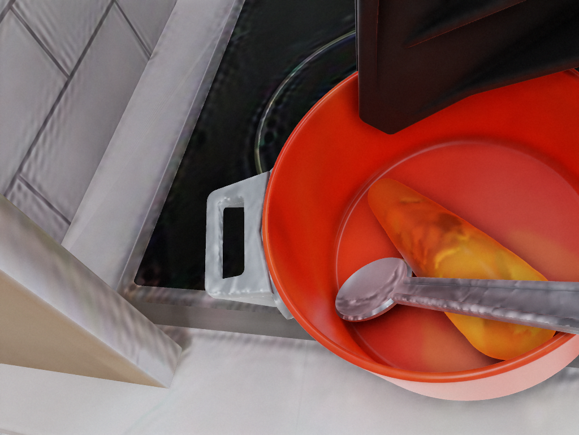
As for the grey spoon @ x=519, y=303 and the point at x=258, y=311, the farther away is the point at x=258, y=311.
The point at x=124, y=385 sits 210 millimeters from the camera.
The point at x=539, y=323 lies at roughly 119 millimeters from the camera.
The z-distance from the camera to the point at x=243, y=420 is 190 millimeters.
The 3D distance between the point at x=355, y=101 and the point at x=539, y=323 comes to 77 millimeters.
